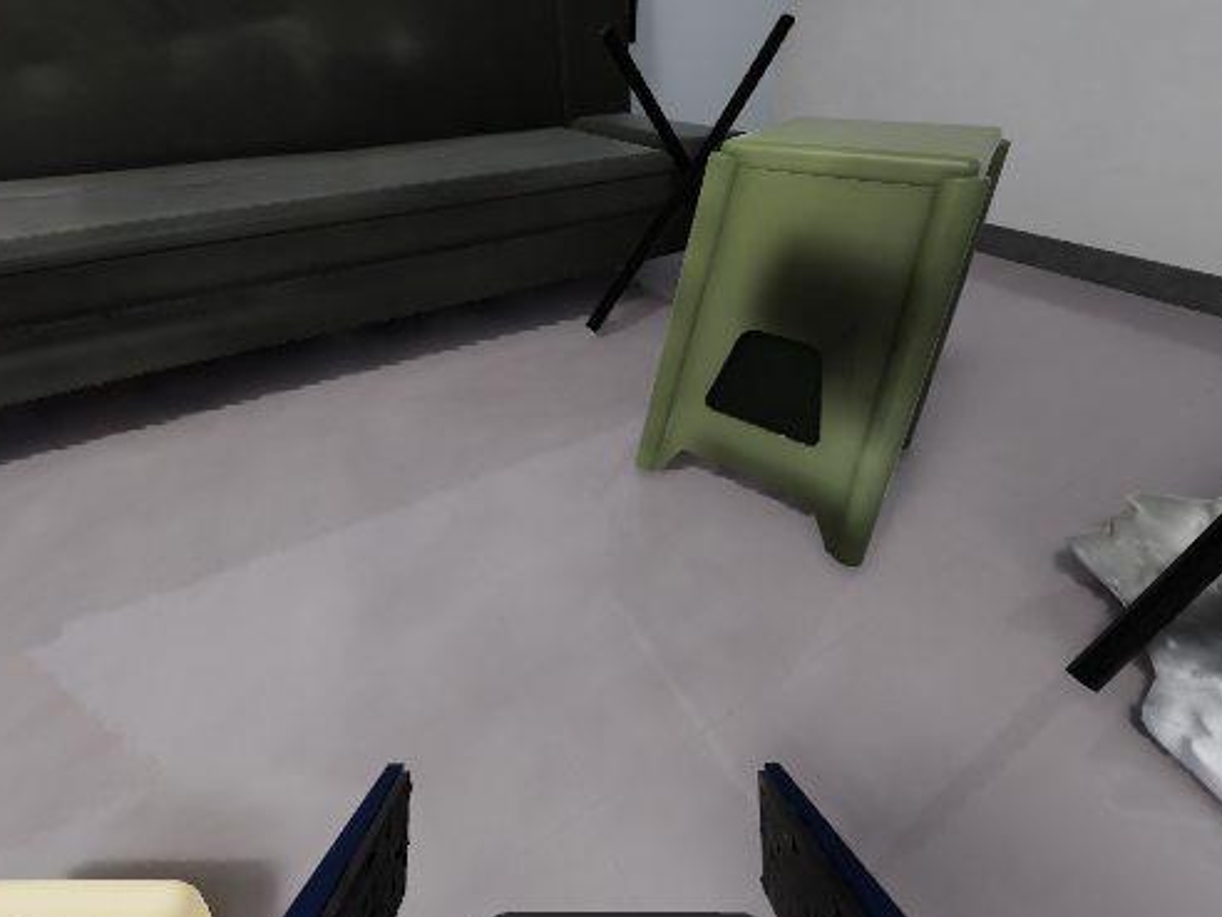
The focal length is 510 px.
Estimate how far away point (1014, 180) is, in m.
1.403
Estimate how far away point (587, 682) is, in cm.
53.0
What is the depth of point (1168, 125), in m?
1.137
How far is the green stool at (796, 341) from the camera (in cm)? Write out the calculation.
Real span ~ 43.3 cm
Endpoints: (752, 478), (869, 119)
Span in the image = sqrt((869 - 752)**2 + (478 - 119)**2) = 378 px
Depth = focal length * real span / span in the image = 510 * 43.3 / 378 = 58.4 cm
